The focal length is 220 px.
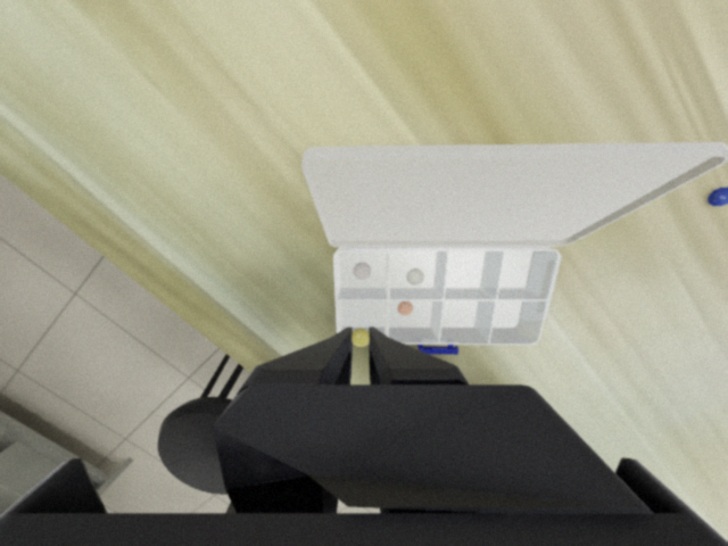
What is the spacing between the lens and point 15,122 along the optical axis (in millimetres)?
133

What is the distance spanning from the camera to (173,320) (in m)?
1.001

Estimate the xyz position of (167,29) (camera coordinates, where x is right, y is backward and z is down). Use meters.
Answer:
(-0.107, -0.120, -0.133)

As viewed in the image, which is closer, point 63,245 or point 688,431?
point 688,431

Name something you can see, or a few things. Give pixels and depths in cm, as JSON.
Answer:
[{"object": "plastic compartment box", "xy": [497, 193], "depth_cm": 8.9}]

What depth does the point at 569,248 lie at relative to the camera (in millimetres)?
149

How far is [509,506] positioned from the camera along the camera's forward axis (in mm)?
30

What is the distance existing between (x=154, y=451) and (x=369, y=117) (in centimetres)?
193.8

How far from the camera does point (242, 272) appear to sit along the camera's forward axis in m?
0.157

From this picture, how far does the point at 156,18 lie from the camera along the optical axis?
4.67 inches

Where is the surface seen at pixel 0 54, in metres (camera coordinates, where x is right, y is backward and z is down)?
(-0.204, -0.124, -0.123)

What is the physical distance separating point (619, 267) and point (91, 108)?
1.154 ft

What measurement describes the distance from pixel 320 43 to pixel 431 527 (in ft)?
0.611

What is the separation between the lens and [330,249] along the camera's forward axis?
0.499ft

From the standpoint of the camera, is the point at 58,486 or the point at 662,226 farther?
the point at 662,226

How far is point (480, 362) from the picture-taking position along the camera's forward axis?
6.90 inches

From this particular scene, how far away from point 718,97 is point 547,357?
0.182 meters

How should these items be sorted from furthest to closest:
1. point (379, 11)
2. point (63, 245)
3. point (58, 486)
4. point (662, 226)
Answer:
point (63, 245)
point (662, 226)
point (379, 11)
point (58, 486)
